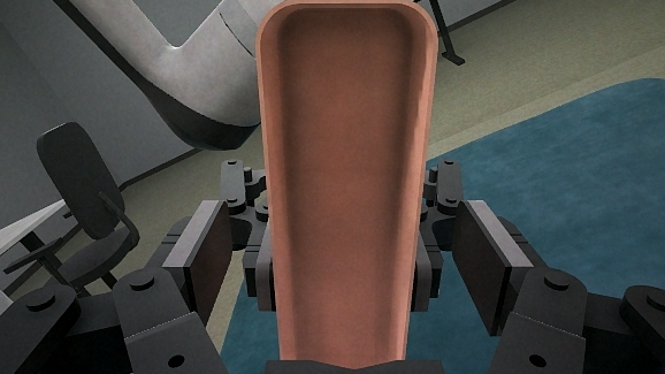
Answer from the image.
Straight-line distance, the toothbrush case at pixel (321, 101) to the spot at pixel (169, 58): 27.1 cm.
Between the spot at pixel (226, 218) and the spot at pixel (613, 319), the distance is 10.3 cm.
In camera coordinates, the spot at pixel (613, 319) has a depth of 8.6 cm.
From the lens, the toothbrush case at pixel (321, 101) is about 13.0 cm away.
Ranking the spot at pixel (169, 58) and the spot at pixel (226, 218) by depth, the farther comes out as the spot at pixel (169, 58).
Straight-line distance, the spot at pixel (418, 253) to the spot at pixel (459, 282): 31.6 cm.
